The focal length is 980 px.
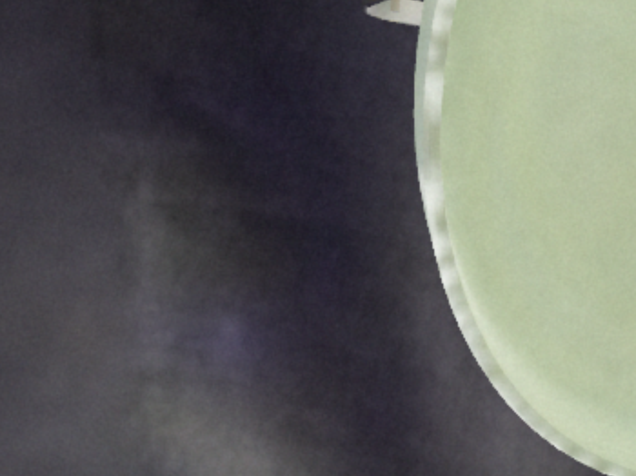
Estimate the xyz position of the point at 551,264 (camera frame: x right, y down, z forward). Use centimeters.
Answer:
(5.3, 0.6, 21.9)

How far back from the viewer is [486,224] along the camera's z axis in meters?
0.206

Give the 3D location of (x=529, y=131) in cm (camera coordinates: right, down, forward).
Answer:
(4.5, -2.3, 20.3)

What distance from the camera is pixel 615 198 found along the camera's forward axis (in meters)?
0.217

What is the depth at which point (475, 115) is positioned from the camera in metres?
0.195

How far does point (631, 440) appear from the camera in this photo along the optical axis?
22.6cm

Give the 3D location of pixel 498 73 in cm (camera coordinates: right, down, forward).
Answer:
(3.7, -3.3, 19.4)

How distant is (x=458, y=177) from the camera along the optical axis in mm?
197

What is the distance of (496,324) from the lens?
0.210 m

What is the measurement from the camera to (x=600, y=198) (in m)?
0.216

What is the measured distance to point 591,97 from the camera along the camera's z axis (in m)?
0.204

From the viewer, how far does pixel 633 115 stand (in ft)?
0.687
